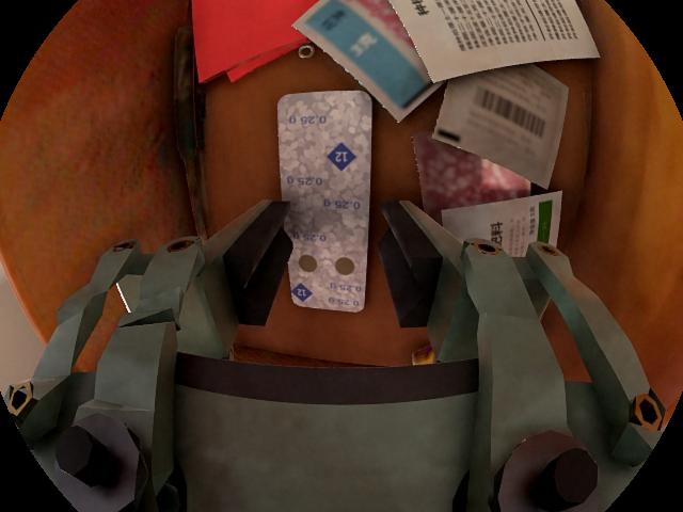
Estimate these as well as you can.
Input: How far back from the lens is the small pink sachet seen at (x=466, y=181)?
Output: 94 mm
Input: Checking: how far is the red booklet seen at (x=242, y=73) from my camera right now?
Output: 86 mm
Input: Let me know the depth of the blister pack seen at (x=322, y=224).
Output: 112 mm
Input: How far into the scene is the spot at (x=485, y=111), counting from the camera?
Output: 77 mm
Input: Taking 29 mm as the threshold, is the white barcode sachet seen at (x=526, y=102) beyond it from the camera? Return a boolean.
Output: True
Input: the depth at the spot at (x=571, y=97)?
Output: 66 mm
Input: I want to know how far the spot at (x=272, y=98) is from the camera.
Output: 93 mm
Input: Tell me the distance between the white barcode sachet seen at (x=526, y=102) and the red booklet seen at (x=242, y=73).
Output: 123 mm
